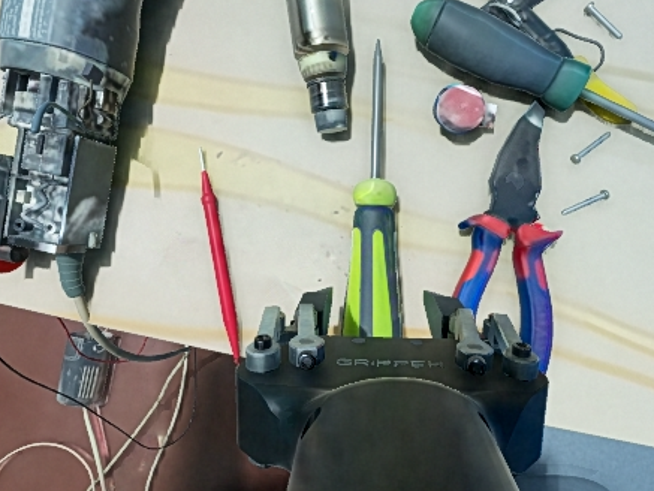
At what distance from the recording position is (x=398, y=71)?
259mm

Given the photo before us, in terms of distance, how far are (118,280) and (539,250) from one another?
0.885 ft

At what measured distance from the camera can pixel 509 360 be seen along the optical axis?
4.38 inches

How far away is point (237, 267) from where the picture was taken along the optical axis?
0.878 feet

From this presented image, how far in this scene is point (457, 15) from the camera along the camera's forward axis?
0.225 meters

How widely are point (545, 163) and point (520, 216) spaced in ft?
0.159

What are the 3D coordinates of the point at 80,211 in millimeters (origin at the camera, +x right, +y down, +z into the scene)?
(-144, -21, 248)

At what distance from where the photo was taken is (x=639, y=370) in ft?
0.786

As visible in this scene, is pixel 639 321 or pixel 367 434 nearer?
pixel 367 434

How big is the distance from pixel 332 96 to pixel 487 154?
4.26 inches

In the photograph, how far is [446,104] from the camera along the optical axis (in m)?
0.237

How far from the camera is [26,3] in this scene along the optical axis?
0.720ft

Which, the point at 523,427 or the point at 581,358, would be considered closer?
the point at 523,427

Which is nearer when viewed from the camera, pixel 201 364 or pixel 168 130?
pixel 168 130

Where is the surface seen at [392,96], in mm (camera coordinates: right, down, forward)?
(46, -101, 259)

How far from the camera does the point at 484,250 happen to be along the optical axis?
23.2 cm

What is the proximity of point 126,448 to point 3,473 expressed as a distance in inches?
9.34
